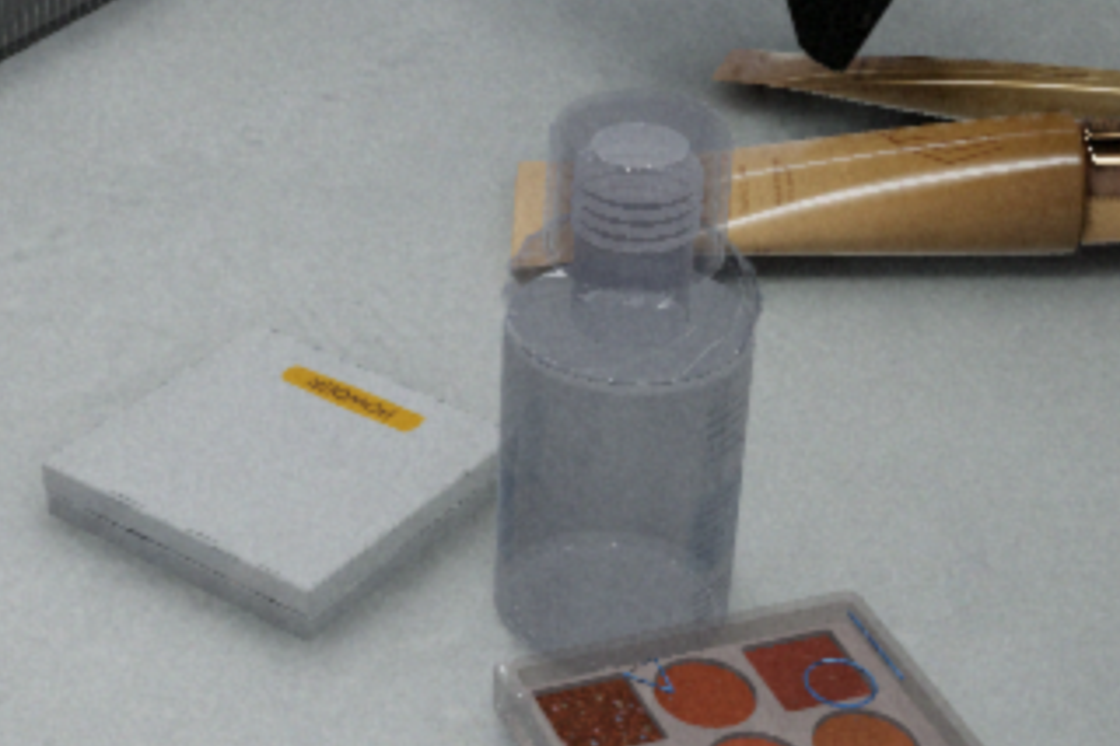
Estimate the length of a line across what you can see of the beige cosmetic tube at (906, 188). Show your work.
Real size ≈ 3.1 cm
Edge pixels: (906, 126), (906, 255)
Size in pixels = 255 − 126 = 129 px
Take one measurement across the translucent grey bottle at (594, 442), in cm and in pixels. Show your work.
Real size ≈ 4.4 cm
Edge pixels: (497, 440), (744, 447)
Size in pixels = √((744 − 497)² + (447 − 440)²) = 247 px
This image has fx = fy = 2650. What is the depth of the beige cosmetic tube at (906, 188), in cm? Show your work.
Distance from the camera = focal length × real size ÷ size in pixels = 2650 × 3.1 ÷ 129 = 63.7 cm
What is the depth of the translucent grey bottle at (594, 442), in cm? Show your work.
Distance from the camera = focal length × real size ÷ size in pixels = 2650 × 4.4 ÷ 247 = 47.2 cm
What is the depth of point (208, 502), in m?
0.52
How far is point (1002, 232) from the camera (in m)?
0.60
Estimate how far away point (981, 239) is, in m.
0.61
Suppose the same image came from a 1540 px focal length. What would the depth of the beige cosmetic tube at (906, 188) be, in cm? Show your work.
Distance from the camera = focal length × real size ÷ size in pixels = 1540 × 3.1 ÷ 129 = 37.0 cm
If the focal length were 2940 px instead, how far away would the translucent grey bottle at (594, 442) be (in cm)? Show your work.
Distance from the camera = focal length × real size ÷ size in pixels = 2940 × 4.4 ÷ 247 = 52.4 cm
